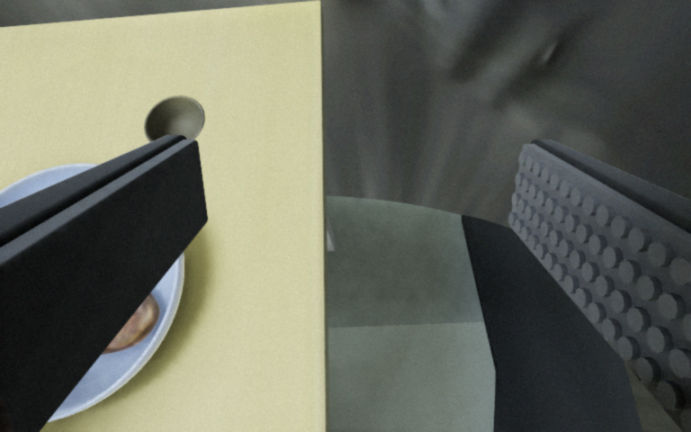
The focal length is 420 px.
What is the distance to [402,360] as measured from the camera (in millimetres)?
1027

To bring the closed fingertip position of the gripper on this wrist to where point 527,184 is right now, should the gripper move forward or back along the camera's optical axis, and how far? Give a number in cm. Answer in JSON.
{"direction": "back", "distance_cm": 2.0}

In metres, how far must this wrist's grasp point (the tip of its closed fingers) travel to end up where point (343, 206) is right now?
1.064

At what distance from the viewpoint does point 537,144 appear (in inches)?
3.61

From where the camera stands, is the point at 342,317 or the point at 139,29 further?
the point at 342,317

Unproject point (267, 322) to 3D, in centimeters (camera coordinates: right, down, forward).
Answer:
(-6.5, 8.8, 34.9)

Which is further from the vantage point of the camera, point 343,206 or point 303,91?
point 343,206

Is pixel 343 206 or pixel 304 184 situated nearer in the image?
pixel 304 184

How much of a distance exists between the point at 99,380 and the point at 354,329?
2.524ft

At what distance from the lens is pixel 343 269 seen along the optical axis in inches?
43.83

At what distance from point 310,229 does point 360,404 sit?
767 millimetres

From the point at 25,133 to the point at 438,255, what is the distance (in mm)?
906

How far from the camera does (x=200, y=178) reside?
3.80 inches

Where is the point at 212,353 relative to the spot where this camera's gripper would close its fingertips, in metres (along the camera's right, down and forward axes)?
(-0.111, 0.124, 0.235)

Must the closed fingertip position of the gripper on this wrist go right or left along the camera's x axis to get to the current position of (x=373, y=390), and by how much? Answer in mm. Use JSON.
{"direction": "right", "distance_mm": 65}

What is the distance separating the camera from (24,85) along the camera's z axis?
45.3cm

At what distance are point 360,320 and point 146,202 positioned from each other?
1.032 metres

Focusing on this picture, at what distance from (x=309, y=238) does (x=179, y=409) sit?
171 mm

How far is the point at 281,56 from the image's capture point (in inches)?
17.34

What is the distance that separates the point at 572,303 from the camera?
1.030 meters

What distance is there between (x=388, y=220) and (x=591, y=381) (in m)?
0.607

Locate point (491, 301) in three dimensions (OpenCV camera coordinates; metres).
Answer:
(0.363, 0.211, 1.044)

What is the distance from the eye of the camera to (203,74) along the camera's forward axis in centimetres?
44.0

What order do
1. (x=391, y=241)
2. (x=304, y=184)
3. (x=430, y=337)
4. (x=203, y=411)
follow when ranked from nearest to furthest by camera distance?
(x=203, y=411) → (x=304, y=184) → (x=430, y=337) → (x=391, y=241)

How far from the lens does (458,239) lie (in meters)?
1.117

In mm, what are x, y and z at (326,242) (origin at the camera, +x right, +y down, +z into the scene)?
(-18, 24, 385)

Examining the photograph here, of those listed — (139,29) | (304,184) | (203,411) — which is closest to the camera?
(203,411)
